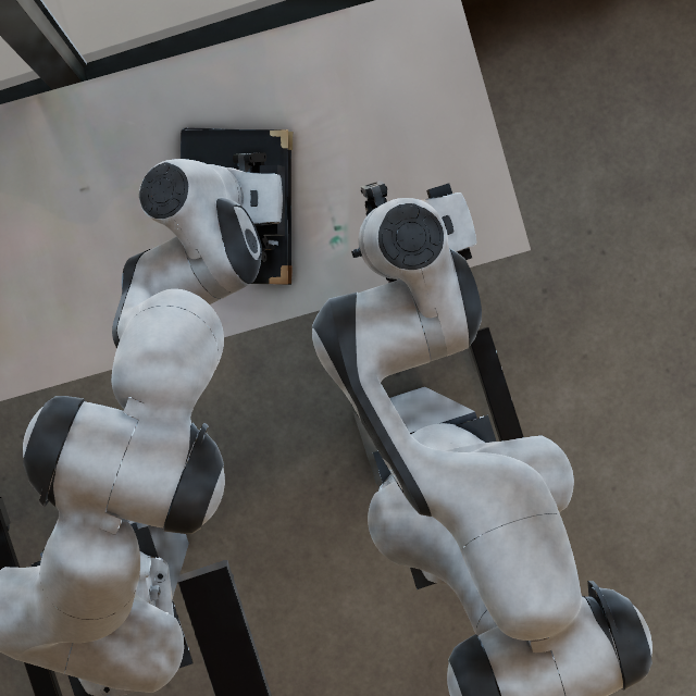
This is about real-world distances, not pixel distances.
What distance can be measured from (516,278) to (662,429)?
1.281 ft

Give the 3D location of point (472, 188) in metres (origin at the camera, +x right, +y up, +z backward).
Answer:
(0.177, 0.227, -2.527)

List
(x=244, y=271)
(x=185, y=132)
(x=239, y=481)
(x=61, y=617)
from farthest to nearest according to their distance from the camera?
(x=239, y=481) > (x=185, y=132) > (x=244, y=271) > (x=61, y=617)

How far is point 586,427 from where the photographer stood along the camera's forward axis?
3.288 m

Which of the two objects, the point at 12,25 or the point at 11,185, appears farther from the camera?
the point at 11,185

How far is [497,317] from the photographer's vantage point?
3.274 meters

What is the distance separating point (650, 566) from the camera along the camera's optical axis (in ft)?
10.826

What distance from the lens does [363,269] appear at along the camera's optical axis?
8.276 ft

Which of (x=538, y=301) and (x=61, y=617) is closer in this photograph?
(x=61, y=617)

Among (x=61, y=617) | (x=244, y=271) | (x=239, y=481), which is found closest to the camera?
(x=61, y=617)

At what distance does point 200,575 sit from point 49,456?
53.0cm

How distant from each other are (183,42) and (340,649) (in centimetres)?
113.6

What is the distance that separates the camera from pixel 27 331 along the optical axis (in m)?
2.501

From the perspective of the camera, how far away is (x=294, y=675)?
3.272 meters

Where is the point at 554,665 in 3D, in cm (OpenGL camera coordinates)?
(21.2, -32.6, -182.9)

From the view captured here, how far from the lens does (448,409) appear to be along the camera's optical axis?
2665mm

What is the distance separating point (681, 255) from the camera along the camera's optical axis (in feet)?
10.789

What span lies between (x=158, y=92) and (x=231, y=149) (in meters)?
0.134

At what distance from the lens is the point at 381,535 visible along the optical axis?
6.983ft

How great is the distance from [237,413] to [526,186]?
67.6 cm

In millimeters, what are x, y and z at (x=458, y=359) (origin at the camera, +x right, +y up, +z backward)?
(203, -21, -3273)

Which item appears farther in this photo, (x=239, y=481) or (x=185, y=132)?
(x=239, y=481)

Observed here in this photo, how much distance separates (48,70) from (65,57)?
0.123 feet
